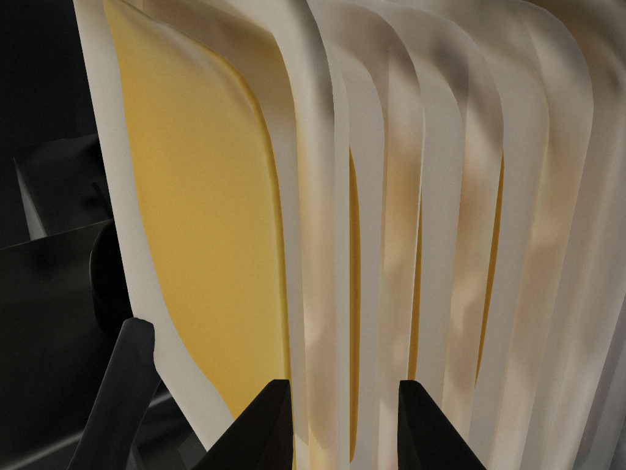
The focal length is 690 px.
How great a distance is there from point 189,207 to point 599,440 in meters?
0.113

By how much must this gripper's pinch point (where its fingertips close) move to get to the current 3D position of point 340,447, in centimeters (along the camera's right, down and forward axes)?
(0.0, 1.2, 2.0)

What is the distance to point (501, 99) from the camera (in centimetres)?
13.9

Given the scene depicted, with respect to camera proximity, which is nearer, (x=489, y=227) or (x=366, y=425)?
(x=489, y=227)

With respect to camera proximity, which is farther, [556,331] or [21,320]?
[21,320]

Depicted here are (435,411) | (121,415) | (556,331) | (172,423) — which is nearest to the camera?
(435,411)

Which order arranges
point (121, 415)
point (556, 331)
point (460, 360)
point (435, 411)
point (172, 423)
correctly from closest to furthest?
point (435, 411), point (460, 360), point (556, 331), point (121, 415), point (172, 423)

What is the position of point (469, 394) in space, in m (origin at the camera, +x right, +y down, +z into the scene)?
(0.030, 0.030, 0.131)

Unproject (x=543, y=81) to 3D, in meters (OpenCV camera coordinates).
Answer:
(0.037, -0.025, 0.112)

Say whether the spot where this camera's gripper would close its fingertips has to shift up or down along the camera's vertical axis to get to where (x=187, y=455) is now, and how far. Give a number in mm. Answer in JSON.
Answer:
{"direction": "down", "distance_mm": 74}

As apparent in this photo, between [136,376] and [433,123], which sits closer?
[433,123]

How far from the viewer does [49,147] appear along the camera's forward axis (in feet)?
1.509

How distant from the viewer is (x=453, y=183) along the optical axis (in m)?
0.136

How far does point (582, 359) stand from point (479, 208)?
0.051 meters

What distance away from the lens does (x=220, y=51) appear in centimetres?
14.3

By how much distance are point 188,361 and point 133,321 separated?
0.029 meters

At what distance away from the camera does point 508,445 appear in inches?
5.75

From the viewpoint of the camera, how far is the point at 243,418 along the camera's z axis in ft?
0.310

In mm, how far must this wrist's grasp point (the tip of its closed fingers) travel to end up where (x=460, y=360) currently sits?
26

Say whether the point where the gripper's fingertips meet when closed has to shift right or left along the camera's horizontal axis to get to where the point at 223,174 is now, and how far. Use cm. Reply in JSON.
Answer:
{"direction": "left", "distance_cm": 2.4}

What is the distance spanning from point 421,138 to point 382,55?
13 millimetres

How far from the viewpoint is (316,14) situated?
110 millimetres

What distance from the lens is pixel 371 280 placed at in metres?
0.144

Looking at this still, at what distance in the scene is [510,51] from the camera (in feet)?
0.397

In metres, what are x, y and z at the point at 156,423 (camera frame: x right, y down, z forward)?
(-0.072, 0.087, 0.321)

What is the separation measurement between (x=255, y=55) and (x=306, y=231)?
0.045 metres
